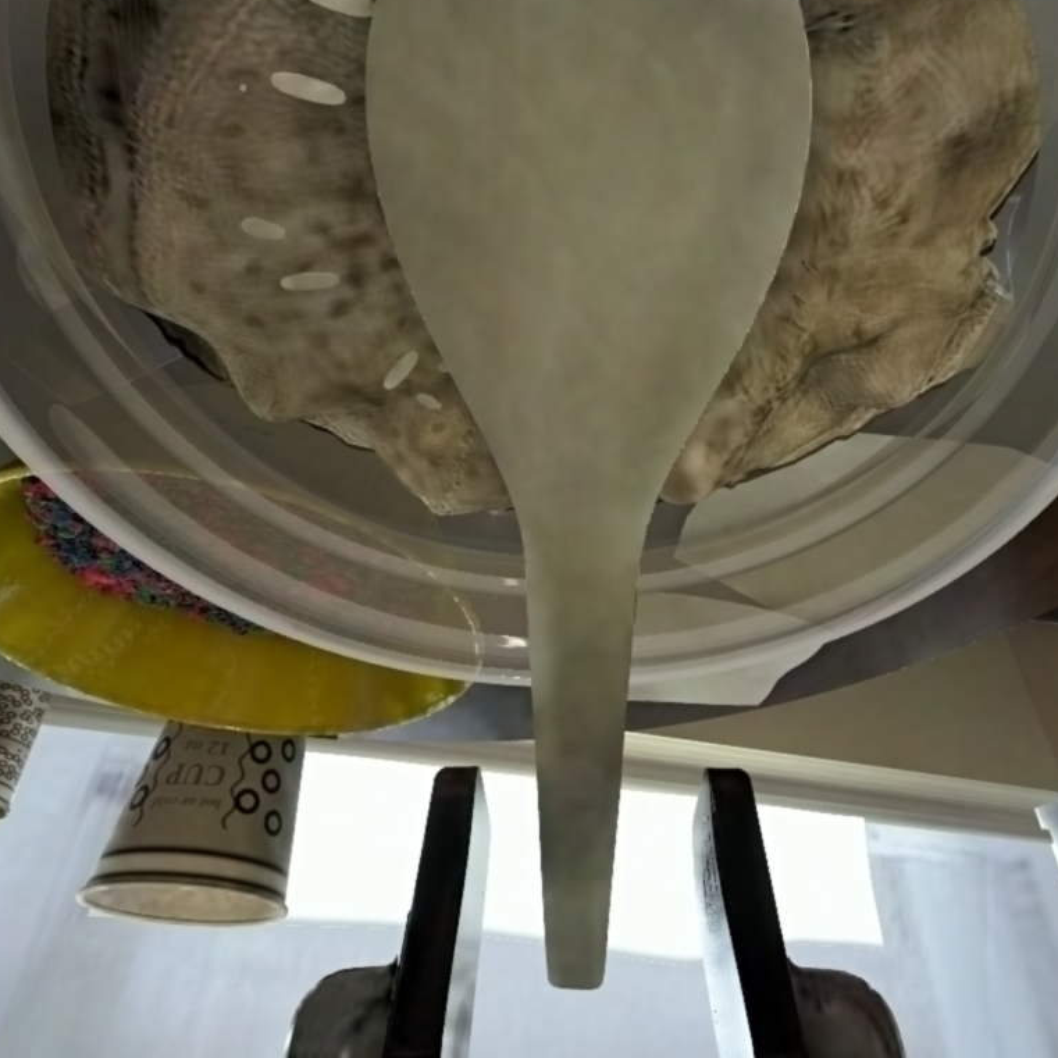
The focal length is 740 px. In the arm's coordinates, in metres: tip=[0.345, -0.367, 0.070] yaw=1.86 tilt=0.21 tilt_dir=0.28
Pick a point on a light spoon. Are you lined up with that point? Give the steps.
Light spoon: pixel (598, 212)
Spot straight below the gripper: (590, 246)
Offset right in the picture ≈ 0.000 m
Offset up in the picture ≈ 0.081 m
Picture right, in the arm's axes = (cos(yaw), sin(yaw)) = (cos(1.86), sin(1.86)) = (-0.285, 0.958)
Picture up, in the arm's axes = (-sin(yaw), cos(yaw)) = (-0.958, -0.285)
Move = offset right · picture right + offset up · picture up = 0.000 · (-0.285, 0.958) + 0.081 · (-0.958, -0.285) = (-0.078, -0.023) m
New position = tip + move = (0.345, -0.367) + (-0.078, -0.023) = (0.267, -0.390) m
Length of the move = √((-0.078)² + (-0.023)²) = 0.081 m
Lined up (within 0.02 m)? 0.081 ≥ 0.02, so no
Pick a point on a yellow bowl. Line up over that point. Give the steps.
Yellow bowl: pixel (185, 684)
Spot straight below the gripper: (590, 246)
Offset right in the picture ≈ -0.170 m
Offset up in the picture ≈ -0.171 m
Picture right, in the arm's axes = (cos(yaw), sin(yaw)) = (cos(1.86), sin(1.86)) = (-0.285, 0.958)
Picture up, in the arm's axes = (-sin(yaw), cos(yaw)) = (-0.958, -0.285)
Move = offset right · picture right + offset up · picture up = -0.170 · (-0.285, 0.958) + (-0.171) · (-0.958, -0.285) = (0.212, -0.114) m
New position = tip + move = (0.345, -0.367) + (0.212, -0.114) = (0.557, -0.481) m
Length of the move = √(0.212² + (-0.114)²) = 0.241 m
Lined up already (within 0.02 m)? 0.241 ≥ 0.02, so no
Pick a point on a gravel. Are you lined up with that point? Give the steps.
Gravel: pixel (120, 580)
Spot straight below the gripper: (590, 246)
Offset right in the picture ≈ -0.183 m
Offset up in the picture ≈ -0.124 m
Picture right, in the arm's axes = (cos(yaw), sin(yaw)) = (cos(1.86), sin(1.86)) = (-0.285, 0.958)
Picture up, in the arm's axes = (-sin(yaw), cos(yaw)) = (-0.958, -0.285)
Move = offset right · picture right + offset up · picture up = -0.183 · (-0.285, 0.958) + (-0.124) · (-0.958, -0.285) = (0.171, -0.140) m
New position = tip + move = (0.345, -0.367) + (0.171, -0.140) = (0.516, -0.507) m
Length of the move = √(0.171² + (-0.140)²) = 0.221 m
Lined up (within 0.02 m)? 0.221 ≥ 0.02, so no
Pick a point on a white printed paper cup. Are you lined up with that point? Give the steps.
White printed paper cup: pixel (191, 800)
Spot straight below the gripper: (590, 246)
Offset right in the picture ≈ -0.176 m
Offset up in the picture ≈ -0.216 m
Picture right, in the arm's axes = (cos(yaw), sin(yaw)) = (cos(1.86), sin(1.86)) = (-0.285, 0.958)
Picture up, in the arm's axes = (-sin(yaw), cos(yaw)) = (-0.958, -0.285)
Move = offset right · picture right + offset up · picture up = -0.176 · (-0.285, 0.958) + (-0.216) · (-0.958, -0.285) = (0.257, -0.107) m
New position = tip + move = (0.345, -0.367) + (0.257, -0.107) = (0.602, -0.474) m
Length of the move = √(0.257² + (-0.107)²) = 0.278 m
Lined up (within 0.02 m)? 0.278 ≥ 0.02, so no
